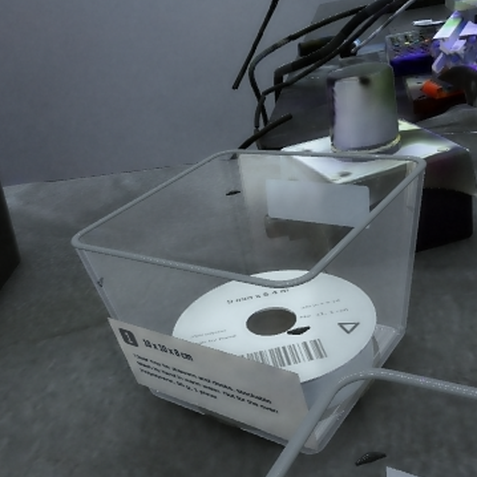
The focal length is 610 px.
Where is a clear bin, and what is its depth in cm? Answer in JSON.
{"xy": [191, 261], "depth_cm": 26.9}
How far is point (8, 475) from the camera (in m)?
0.230
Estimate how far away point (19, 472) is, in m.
0.230
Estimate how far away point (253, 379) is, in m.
0.196
